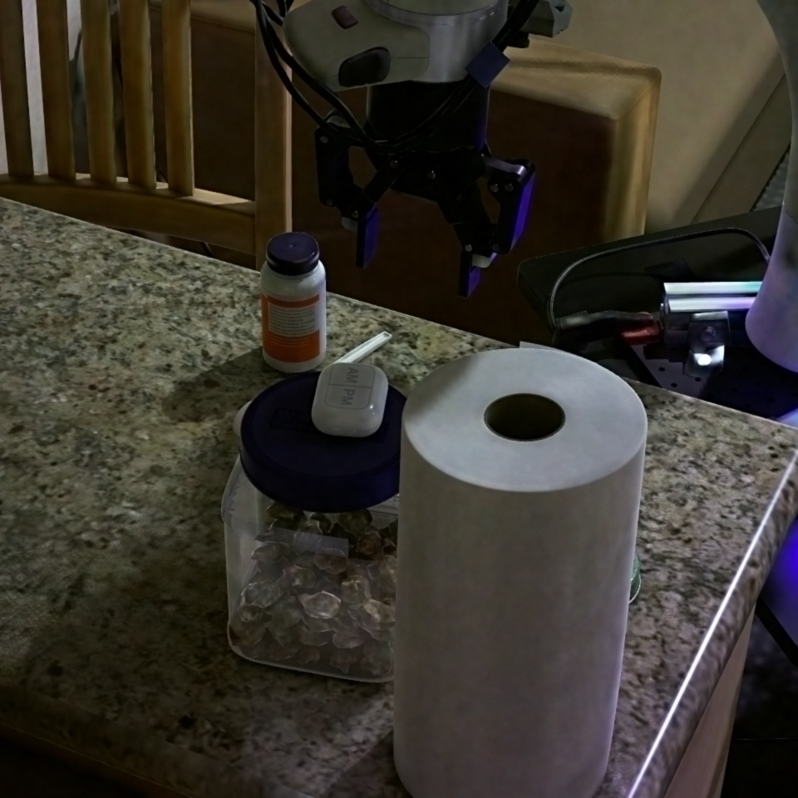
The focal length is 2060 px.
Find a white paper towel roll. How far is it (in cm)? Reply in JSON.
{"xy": [472, 622], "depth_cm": 115.8}
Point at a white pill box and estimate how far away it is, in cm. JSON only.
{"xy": [360, 410], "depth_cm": 128.1}
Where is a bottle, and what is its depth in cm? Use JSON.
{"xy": [294, 320], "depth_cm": 158.8}
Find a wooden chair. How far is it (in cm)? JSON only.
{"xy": [61, 185], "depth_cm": 226.2}
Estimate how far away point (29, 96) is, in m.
2.701
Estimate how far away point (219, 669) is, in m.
1.375
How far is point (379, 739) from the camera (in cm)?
132.8
